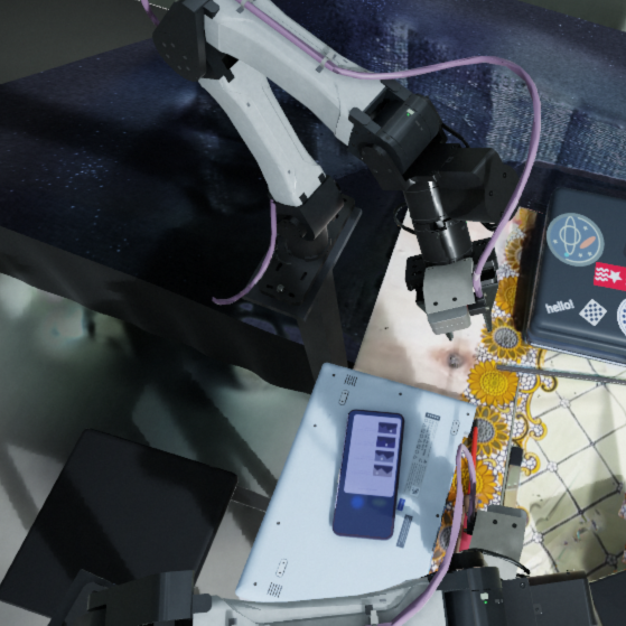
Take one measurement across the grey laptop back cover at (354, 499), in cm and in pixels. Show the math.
Physical span ≈ 21.7 cm
Edges: (279, 477), (439, 525)
Span in the image = √((439 - 279)² + (525 - 477)²) = 167 px
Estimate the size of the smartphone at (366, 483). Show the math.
Physical span ≈ 16.5 cm
Edges: (361, 538), (375, 411)
Span in the image = √((375 - 361)² + (538 - 411)²) = 128 px
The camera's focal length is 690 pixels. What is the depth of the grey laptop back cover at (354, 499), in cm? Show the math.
Depth = focal length × physical span / span in the image = 690 × 21.7 / 167 = 89.7 cm
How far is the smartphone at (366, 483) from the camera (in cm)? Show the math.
Depth = focal length × physical span / span in the image = 690 × 16.5 / 128 = 88.9 cm
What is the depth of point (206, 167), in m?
1.441
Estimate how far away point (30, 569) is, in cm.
120.4
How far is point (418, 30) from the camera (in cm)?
113.0
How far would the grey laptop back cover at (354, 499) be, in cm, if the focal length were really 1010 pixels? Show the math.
Depth = focal length × physical span / span in the image = 1010 × 21.7 / 167 = 131.2 cm
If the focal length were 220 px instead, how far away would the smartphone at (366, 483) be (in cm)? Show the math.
Depth = focal length × physical span / span in the image = 220 × 16.5 / 128 = 28.4 cm
